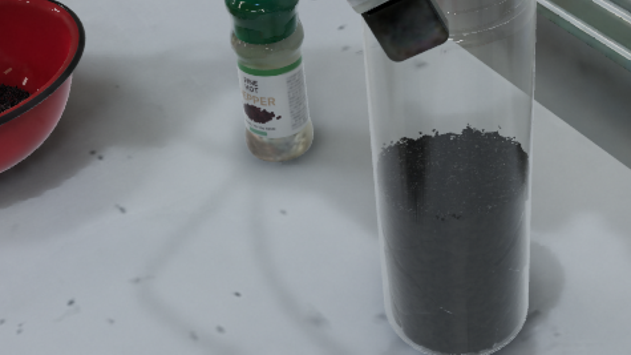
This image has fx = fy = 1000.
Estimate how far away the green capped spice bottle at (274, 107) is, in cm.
54.7
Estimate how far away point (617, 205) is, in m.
0.500
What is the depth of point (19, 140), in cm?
53.5
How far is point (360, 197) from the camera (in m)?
0.522
